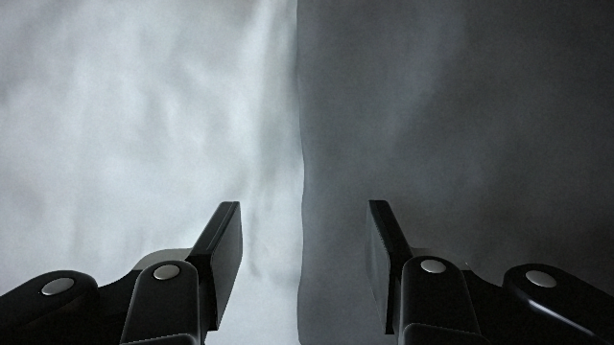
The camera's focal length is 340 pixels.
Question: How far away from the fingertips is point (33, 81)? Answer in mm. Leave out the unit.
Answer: 158

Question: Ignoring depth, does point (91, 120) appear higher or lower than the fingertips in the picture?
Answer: higher

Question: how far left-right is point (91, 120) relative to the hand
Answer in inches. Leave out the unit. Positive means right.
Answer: -4.2

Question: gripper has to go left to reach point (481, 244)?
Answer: no

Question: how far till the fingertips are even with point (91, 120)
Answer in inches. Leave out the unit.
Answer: 2.5

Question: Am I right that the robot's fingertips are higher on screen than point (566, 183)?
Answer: no

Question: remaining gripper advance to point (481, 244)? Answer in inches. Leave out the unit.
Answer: 2.1

